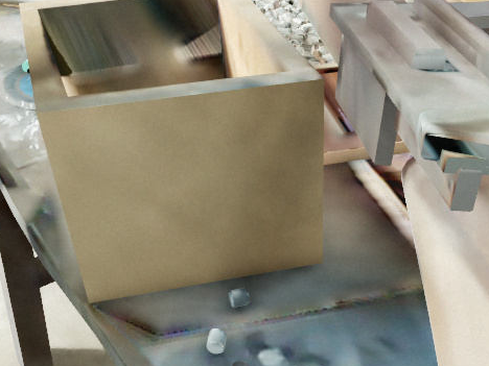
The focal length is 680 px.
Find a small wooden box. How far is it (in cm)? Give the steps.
Pixel: (178, 155)
Edge pixels: (48, 154), (323, 110)
Size in pixels = sqrt((323 - 48)^2 + (154 - 110)^2) = 278 px
Actual size: about 14.2 cm
Depth = focal length * actual size / size in pixels = 680 * 14.2 / 278 = 34.7 cm
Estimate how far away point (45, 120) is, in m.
0.320
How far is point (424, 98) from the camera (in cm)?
23.2
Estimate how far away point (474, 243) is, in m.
0.226
